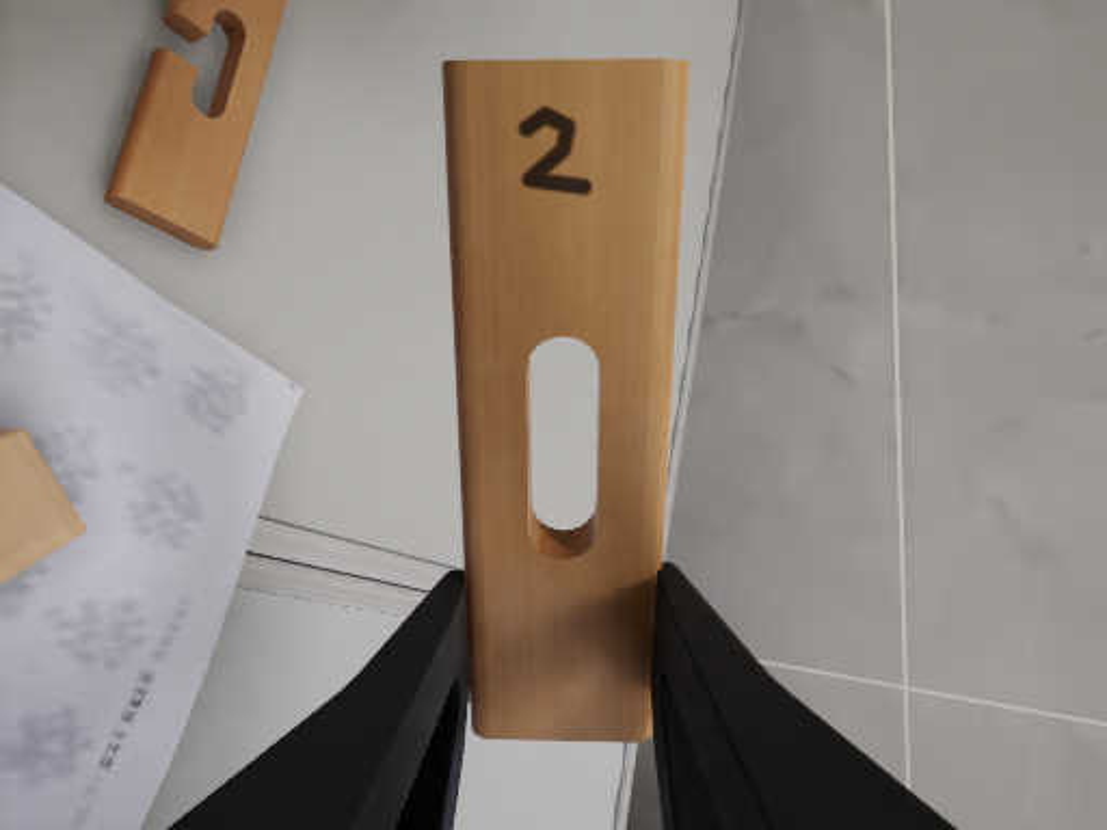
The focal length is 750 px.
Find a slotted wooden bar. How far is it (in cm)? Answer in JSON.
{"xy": [524, 204], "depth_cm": 8.6}
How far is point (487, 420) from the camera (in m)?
0.095
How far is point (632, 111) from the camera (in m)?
0.083
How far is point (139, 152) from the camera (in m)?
0.180
